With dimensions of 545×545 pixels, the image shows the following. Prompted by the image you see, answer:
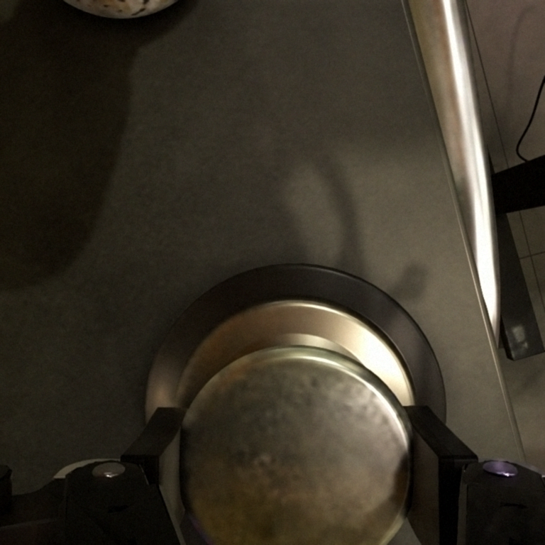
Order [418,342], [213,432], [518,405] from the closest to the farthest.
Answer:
[213,432] → [418,342] → [518,405]

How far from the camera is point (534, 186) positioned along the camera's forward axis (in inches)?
29.29

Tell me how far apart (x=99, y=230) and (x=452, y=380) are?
0.401ft

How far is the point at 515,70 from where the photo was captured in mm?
1029

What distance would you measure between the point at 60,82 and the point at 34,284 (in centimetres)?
6.4

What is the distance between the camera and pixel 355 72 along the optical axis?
17.2 centimetres

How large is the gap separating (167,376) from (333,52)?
0.364ft

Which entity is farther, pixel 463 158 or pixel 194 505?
pixel 463 158

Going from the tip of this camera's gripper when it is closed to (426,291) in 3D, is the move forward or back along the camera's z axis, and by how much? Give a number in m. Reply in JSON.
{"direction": "forward", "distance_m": 0.038}

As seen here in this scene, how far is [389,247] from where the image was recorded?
17.3 centimetres

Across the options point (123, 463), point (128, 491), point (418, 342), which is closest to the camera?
point (128, 491)

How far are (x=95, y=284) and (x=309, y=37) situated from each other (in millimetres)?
103

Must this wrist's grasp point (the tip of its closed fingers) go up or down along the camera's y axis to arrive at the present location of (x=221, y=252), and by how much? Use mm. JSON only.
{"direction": "up", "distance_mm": 49}

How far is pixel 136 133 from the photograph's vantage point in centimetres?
17.1

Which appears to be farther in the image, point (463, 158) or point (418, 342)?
point (463, 158)

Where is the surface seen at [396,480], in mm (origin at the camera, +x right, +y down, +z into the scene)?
(26, 43, 114)

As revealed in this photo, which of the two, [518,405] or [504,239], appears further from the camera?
[518,405]

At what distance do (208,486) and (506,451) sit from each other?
0.357 feet

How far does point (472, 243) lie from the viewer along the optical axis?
9.97 inches

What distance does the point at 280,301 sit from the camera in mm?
140

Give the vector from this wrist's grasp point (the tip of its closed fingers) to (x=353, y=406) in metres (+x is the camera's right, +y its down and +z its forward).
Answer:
(0.012, -0.015, -0.024)

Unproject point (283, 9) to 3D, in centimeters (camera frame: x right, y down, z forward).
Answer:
(0.3, -8.3, 17.1)

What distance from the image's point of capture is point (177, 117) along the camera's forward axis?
0.171 metres

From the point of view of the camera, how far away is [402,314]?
144 mm

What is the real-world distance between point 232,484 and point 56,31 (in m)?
0.144

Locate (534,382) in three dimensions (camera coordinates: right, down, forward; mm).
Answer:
(503, 211, 1045)

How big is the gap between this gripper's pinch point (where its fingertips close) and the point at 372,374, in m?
0.035
